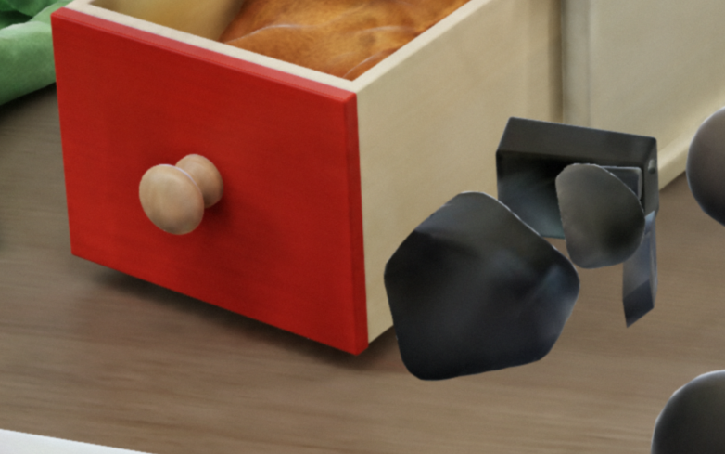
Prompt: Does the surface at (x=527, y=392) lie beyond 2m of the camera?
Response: No.

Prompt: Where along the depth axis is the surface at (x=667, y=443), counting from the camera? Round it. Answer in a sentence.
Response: The range from the camera to the surface at (x=667, y=443) is 0.8m.

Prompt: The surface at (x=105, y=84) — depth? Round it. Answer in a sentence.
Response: Along the camera's viewing axis, the surface at (x=105, y=84) is 1.2m out.

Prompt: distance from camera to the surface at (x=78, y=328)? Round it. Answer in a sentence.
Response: Looking through the camera, the surface at (x=78, y=328) is about 1.2m away.

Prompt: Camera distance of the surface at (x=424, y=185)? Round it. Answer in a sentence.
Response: The distance from the camera to the surface at (x=424, y=185) is 1.2m.

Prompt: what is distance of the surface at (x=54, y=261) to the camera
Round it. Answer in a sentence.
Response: The surface at (x=54, y=261) appears at a camera distance of 1.3m.

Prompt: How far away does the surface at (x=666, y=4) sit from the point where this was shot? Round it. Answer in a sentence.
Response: The camera is separated from the surface at (x=666, y=4) by 1.3m.

